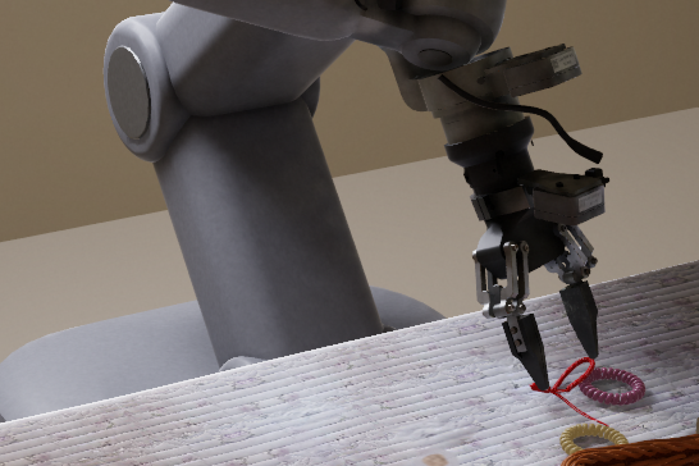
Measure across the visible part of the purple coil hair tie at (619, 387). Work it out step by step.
Physical span ≈ 5.2 cm
Endpoints: (582, 380), (645, 393)
Span in the image = sqrt((645 - 582)^2 + (393 - 380)^2) = 64 px
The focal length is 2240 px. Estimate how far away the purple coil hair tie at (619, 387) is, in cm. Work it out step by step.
Depth = focal length * physical span / span in the image = 2240 * 5.2 / 64 = 182.0 cm
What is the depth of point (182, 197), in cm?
233.3
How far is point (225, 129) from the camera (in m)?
2.323
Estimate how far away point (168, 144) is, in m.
2.334
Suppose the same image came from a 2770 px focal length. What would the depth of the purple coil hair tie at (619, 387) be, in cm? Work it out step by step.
Depth = focal length * physical span / span in the image = 2770 * 5.2 / 64 = 225.1 cm
